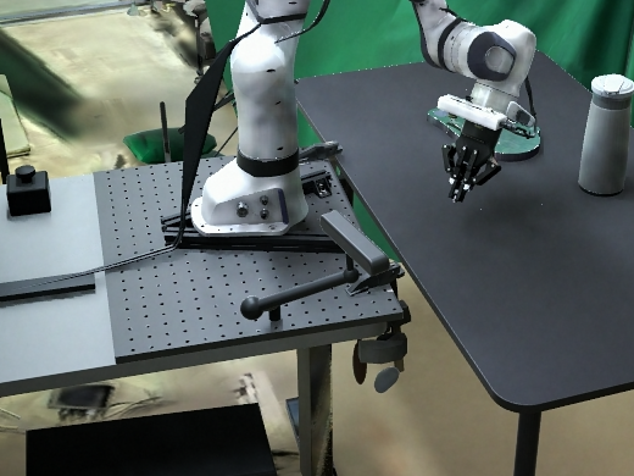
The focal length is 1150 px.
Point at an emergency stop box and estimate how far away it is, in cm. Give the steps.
Pixel: (32, 189)
Opposite edges: (25, 164), (31, 214)
Size in pixels = sqrt((31 - 25)^2 + (214 - 164)^2) = 50 px
Actual size: about 10.0 cm
Depth = focal length * actual size / size in pixels = 1150 * 10.0 / 50 = 230.0 cm
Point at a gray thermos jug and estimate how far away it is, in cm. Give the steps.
Pixel: (602, 120)
Opposite edges: (584, 142), (629, 147)
Size in pixels = sqrt((629 - 584)^2 + (147 - 142)^2) = 45 px
Actual size: about 9.0 cm
Depth = focal length * actual size / size in pixels = 1150 * 9.0 / 45 = 230.0 cm
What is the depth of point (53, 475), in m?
2.18
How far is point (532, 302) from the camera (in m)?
2.05
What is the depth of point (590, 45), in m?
2.99
